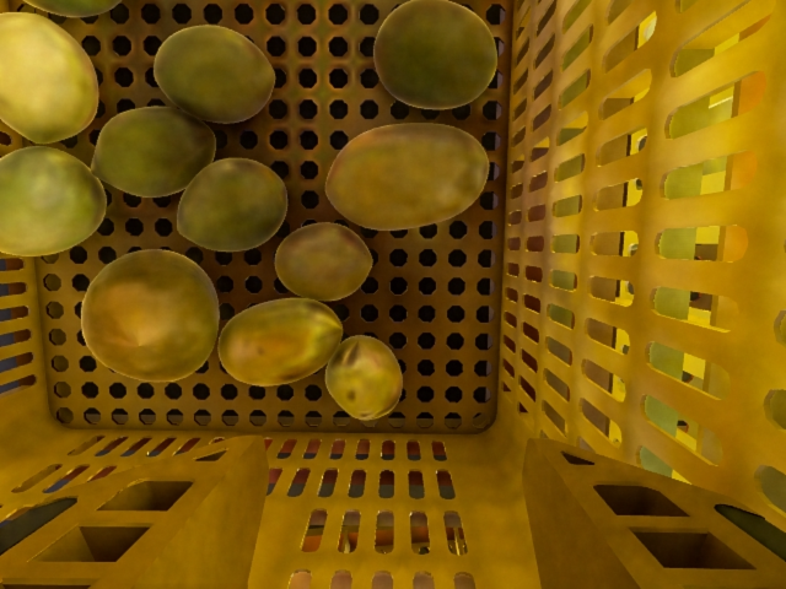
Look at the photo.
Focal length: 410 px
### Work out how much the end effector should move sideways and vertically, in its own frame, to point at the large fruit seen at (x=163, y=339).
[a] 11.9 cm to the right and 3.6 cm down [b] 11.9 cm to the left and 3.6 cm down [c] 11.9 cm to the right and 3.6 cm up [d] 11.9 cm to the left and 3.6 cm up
b

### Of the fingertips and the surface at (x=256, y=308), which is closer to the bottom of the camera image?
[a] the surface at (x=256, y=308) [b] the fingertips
b

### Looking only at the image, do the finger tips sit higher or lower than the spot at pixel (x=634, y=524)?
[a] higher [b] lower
a

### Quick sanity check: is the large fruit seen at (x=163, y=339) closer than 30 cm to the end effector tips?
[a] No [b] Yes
b

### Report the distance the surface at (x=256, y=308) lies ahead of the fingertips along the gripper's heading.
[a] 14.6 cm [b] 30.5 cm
a

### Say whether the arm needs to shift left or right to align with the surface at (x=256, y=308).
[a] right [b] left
b

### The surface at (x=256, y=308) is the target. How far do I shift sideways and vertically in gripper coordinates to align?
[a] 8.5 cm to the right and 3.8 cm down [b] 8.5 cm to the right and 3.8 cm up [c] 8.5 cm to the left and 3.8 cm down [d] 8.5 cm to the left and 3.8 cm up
c

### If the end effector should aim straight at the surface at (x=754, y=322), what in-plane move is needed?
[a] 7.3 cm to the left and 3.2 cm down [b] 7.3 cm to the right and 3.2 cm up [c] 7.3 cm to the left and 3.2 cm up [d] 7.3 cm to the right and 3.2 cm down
b

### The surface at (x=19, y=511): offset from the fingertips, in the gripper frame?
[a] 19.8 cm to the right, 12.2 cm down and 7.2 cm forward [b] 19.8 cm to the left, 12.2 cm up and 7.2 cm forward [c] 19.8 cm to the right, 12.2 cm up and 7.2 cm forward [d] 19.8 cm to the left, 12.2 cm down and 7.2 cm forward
d

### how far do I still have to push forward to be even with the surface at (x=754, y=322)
0.5 cm.

